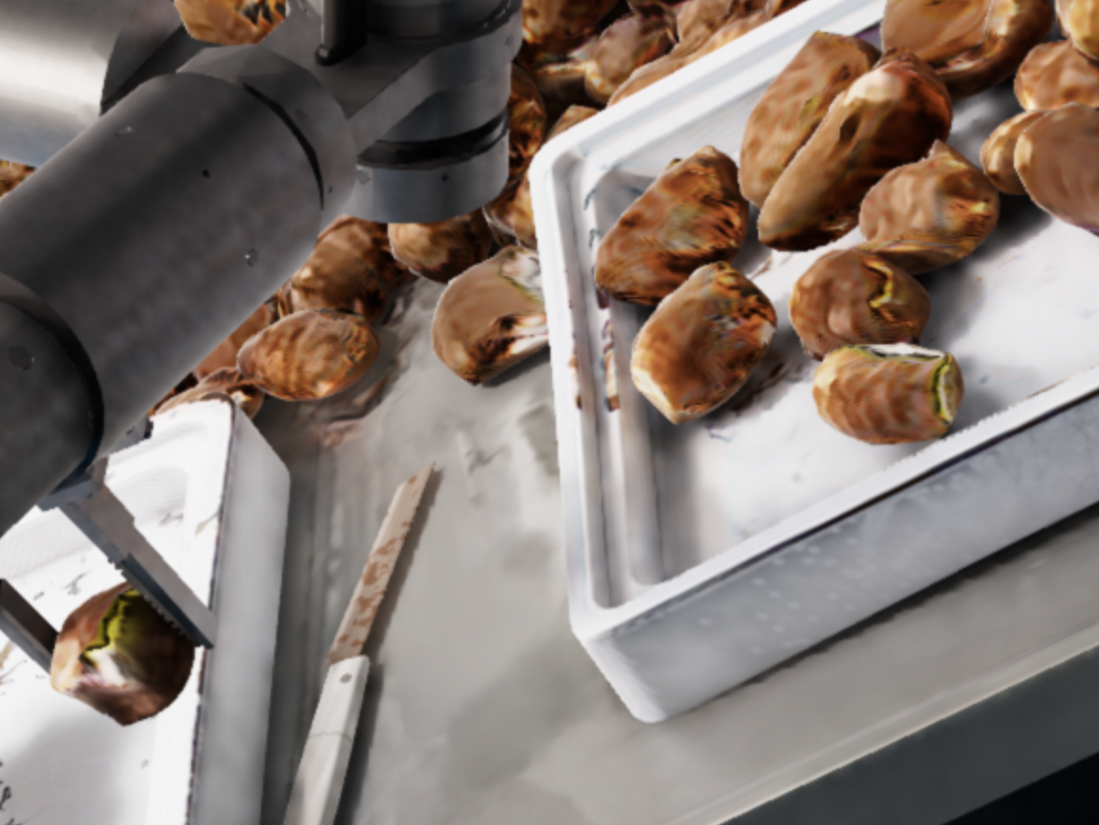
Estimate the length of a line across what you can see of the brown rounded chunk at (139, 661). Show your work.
True size: about 5.0 cm
Edges: (64, 621), (184, 685)
Size in pixels = sqrt((184 - 64)^2 + (685 - 621)^2) = 136 px
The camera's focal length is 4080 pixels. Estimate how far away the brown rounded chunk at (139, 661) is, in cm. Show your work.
Depth = focal length * true size / size in pixels = 4080 * 5.0 / 136 = 150.0 cm
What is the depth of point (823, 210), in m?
1.53
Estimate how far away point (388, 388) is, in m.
1.68
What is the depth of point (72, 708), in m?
1.61
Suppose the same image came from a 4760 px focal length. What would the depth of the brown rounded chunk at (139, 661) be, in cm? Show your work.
Depth = focal length * true size / size in pixels = 4760 * 5.0 / 136 = 175.0 cm
